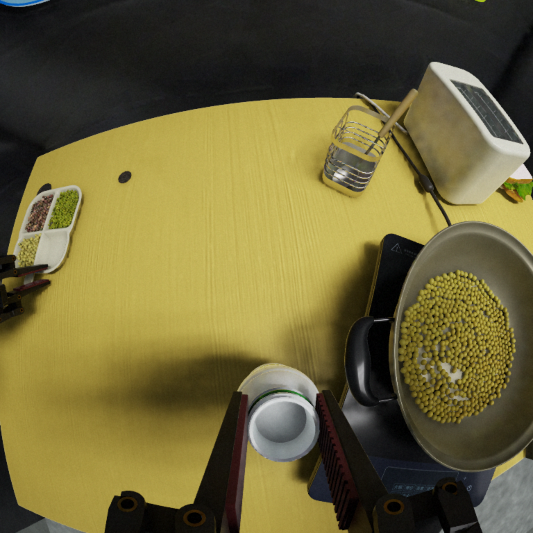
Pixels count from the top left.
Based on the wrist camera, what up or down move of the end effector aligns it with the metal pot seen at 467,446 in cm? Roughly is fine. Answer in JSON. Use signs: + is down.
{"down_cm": 13}

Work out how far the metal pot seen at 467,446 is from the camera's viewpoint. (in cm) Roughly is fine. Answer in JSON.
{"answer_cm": 20}

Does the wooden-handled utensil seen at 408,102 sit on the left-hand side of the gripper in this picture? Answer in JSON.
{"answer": false}

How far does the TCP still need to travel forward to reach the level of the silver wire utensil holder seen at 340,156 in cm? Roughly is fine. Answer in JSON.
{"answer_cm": 32}

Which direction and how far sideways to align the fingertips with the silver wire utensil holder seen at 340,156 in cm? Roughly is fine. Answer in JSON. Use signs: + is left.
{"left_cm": -12}

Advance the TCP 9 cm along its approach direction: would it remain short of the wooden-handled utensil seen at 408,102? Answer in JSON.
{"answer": true}

